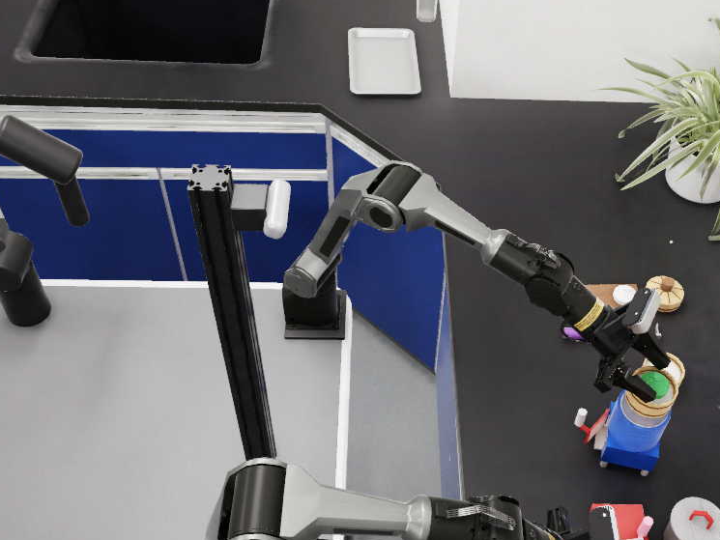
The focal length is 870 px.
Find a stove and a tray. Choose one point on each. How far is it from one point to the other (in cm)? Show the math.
Stove: pixel (630, 437), depth ≈ 135.5 cm
Tray: pixel (371, 61), depth ≈ 208.2 cm
Gap across the image ≈ 92.8 cm
Depth gap = 208.2 - 135.5 = 72.7 cm
Total distance = sqrt(gap across the image^2 + depth gap^2) = sqrt(92.8^2 + 72.7^2) = 117.9 cm
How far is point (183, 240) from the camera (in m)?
2.30
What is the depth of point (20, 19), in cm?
206.2
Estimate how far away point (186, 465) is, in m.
1.37
